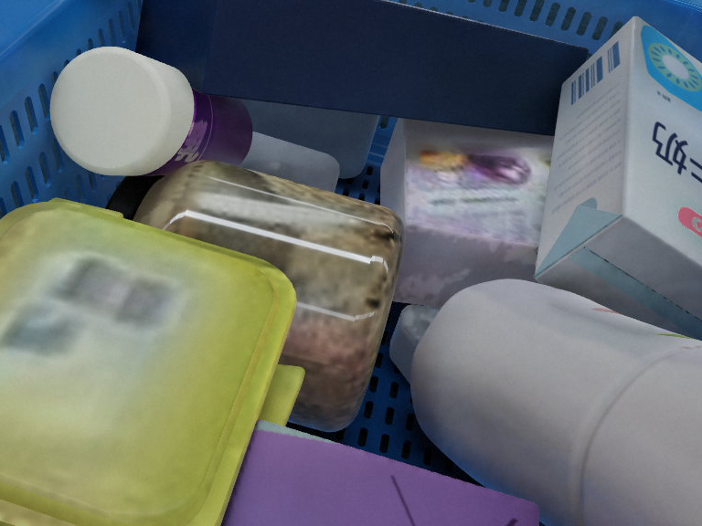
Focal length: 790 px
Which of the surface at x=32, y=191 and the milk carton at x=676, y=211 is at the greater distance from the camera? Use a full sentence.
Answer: Of the surface at x=32, y=191 and the milk carton at x=676, y=211, the one farther from the camera is the surface at x=32, y=191.
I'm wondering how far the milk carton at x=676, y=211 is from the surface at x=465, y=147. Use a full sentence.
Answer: Measured in 3D, the distance from the surface at x=465, y=147 to the milk carton at x=676, y=211 is 3.8 in.
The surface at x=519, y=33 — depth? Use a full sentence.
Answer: The surface at x=519, y=33 is at a depth of 11.7 in.
